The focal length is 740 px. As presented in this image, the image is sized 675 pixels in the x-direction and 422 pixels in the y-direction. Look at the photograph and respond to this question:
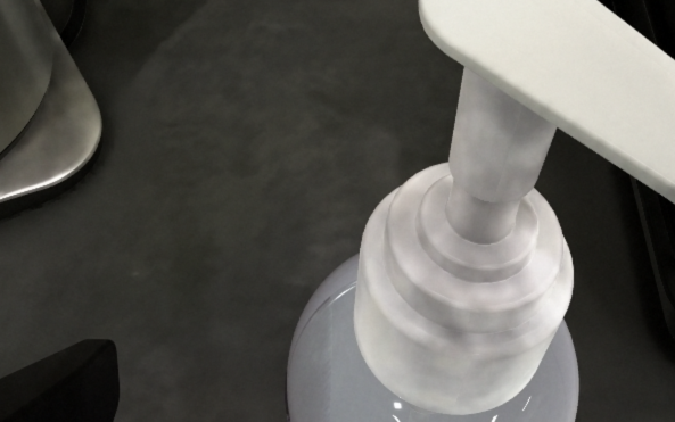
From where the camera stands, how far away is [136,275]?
28.9cm

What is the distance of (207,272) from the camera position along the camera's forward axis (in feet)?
0.952

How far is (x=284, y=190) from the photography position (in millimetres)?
314

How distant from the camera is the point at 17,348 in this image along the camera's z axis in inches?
10.64

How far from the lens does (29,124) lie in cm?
30.5

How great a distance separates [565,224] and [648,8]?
0.300ft

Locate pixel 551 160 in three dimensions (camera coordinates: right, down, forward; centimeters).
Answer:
(9.5, -2.2, 32.6)

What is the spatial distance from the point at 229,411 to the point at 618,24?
0.733ft

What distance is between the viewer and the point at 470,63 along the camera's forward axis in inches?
2.32

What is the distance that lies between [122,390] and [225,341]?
0.128 ft

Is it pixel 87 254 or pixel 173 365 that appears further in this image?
pixel 87 254

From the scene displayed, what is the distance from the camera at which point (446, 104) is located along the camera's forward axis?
1.133 feet

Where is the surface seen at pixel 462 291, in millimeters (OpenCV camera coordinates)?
(14, 9, 81)

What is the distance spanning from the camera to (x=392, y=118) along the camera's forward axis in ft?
1.113

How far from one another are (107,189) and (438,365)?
0.252 metres

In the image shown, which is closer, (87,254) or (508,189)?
(508,189)

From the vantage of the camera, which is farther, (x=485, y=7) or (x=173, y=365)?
(x=173, y=365)
